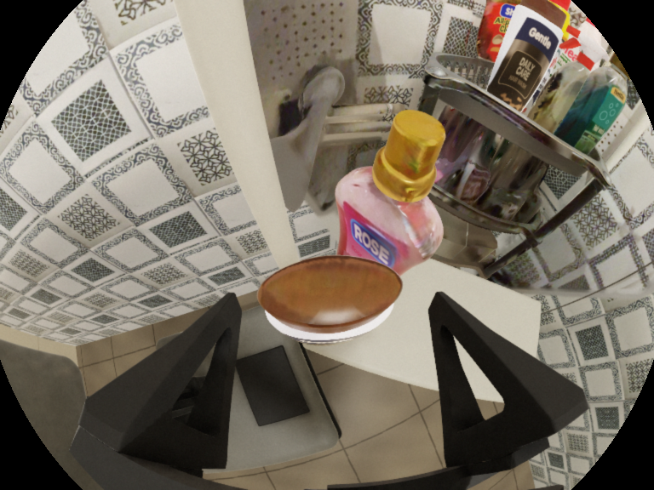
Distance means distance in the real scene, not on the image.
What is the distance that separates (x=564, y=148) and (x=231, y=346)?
0.413 meters

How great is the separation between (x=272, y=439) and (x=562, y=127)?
2.958 feet

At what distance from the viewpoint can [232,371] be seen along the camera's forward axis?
87 mm

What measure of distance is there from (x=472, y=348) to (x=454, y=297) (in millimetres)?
300

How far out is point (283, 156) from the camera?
13.93 inches

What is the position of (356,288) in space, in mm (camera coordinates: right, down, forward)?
(14, 21, 110)

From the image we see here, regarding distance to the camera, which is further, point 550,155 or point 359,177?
point 550,155

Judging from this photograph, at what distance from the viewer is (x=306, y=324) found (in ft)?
0.344

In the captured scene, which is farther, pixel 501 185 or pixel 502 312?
pixel 501 185

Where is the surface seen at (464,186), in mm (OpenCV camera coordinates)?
(261, -111, 392)

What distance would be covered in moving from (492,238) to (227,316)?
0.638m

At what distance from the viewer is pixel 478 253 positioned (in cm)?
53.2

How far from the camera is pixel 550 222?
309mm

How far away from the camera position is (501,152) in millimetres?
322

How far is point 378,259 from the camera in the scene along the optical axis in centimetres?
22.0

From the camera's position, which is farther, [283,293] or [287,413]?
[287,413]

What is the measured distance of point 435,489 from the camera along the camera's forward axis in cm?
4.5
